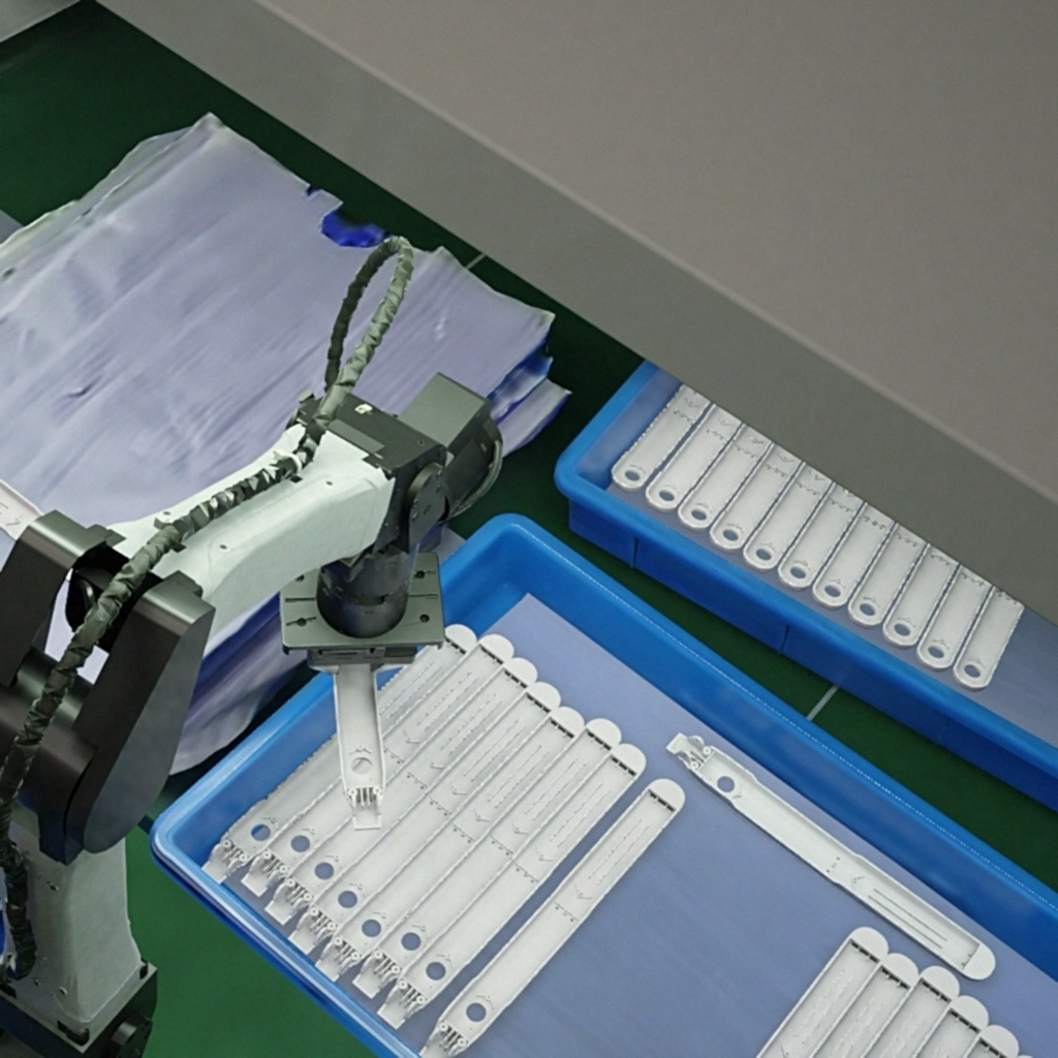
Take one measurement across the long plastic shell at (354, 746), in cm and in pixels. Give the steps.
Actual size ≈ 2.8 cm
Opposite edges: (339, 748), (383, 745)
Size in pixels = √((383 − 339)² + (748 − 745)²) = 44 px
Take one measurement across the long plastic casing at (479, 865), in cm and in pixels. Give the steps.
Actual size ≈ 26.6 cm
Opposite edges: (360, 989), (615, 725)
Size in pixels = √((615 − 360)² + (989 − 725)²) = 367 px
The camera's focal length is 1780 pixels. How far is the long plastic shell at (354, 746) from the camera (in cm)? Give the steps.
Depth = focal length × actual size ÷ size in pixels = 1780 × 2.8 ÷ 44 = 113.3 cm
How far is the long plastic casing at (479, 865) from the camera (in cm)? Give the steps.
Depth = focal length × actual size ÷ size in pixels = 1780 × 26.6 ÷ 367 = 129.0 cm
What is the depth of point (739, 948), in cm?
121.6
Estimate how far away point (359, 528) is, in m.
0.926
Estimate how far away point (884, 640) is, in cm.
137.4
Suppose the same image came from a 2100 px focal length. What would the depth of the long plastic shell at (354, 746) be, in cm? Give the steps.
Depth = focal length × actual size ÷ size in pixels = 2100 × 2.8 ÷ 44 = 133.6 cm
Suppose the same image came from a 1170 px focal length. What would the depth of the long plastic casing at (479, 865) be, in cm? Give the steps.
Depth = focal length × actual size ÷ size in pixels = 1170 × 26.6 ÷ 367 = 84.8 cm
